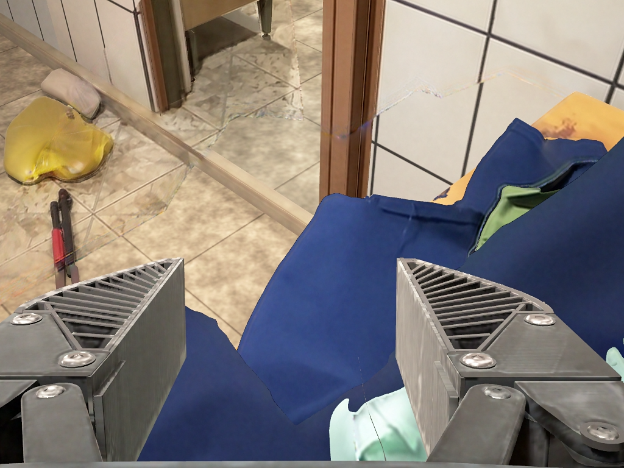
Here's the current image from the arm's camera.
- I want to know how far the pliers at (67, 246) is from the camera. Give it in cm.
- 172.5 centimeters
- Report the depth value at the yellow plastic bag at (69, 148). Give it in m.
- 1.949 meters
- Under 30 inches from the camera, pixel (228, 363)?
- yes
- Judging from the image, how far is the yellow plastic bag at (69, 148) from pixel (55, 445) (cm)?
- 200.4 centimeters
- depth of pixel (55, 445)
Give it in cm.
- 7.8 centimeters
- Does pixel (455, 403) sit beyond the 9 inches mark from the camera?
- no
